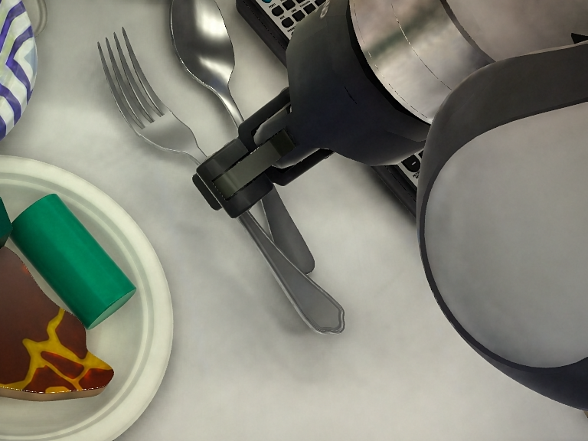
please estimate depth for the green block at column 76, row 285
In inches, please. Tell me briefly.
Depth: 22.0 inches.
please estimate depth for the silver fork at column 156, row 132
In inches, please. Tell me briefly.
Depth: 24.3 inches.
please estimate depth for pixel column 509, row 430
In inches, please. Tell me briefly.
Depth: 26.1 inches.
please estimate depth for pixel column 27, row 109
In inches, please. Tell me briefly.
Depth: 24.4 inches.
